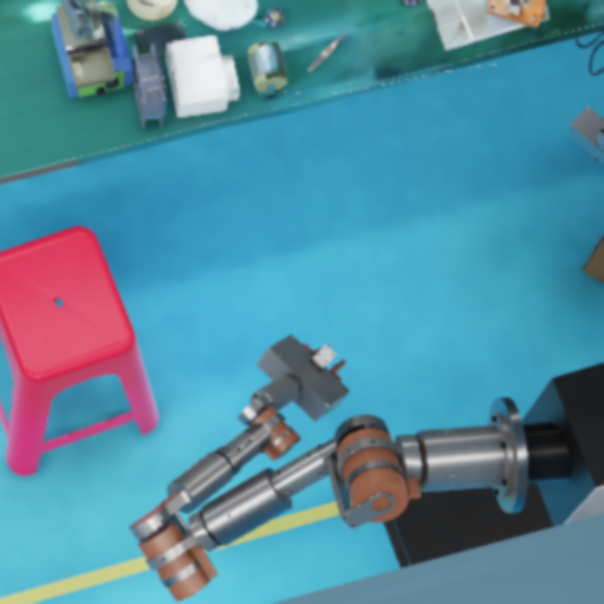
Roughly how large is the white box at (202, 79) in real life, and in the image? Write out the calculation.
True size ≈ 13.9 cm
Edge pixels: (195, 38), (209, 112)
Size in the image = √((209 - 195)² + (112 - 38)²) = 75 px
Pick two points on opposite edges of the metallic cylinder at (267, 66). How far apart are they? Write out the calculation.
True size ≈ 10.1 cm
Edge pixels: (262, 42), (273, 93)
Size in the image = √((273 - 262)² + (93 - 42)²) = 52 px
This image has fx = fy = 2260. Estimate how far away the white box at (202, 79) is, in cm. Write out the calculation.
Distance = focal length · true size / size in the image = 2260 · 13.9 / 75 = 418.9 cm
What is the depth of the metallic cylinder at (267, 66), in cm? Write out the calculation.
Distance = focal length · true size / size in the image = 2260 · 10.1 / 52 = 439.0 cm
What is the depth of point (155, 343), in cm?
476.8
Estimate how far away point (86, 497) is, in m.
4.655
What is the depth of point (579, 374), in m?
3.384
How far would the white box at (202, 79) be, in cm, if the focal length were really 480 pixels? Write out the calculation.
Distance = focal length · true size / size in the image = 480 · 13.9 / 75 = 89.0 cm
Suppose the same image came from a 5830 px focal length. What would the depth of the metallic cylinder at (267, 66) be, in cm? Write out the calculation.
Distance = focal length · true size / size in the image = 5830 · 10.1 / 52 = 1132.4 cm
